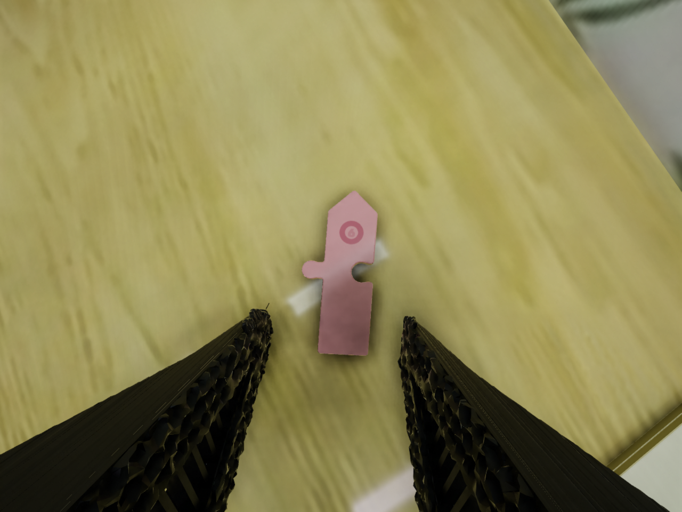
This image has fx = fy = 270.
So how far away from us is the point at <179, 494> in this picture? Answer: 5.9 cm from the camera.
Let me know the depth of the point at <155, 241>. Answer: 12.3 cm, roughly.
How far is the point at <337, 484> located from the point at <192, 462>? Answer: Somewhere around 7.2 cm.
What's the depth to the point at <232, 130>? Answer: It's 13.0 cm away.
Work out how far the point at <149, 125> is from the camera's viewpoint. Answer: I'd say 13.2 cm.
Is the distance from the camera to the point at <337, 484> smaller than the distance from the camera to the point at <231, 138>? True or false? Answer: true
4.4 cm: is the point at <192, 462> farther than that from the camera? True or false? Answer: true
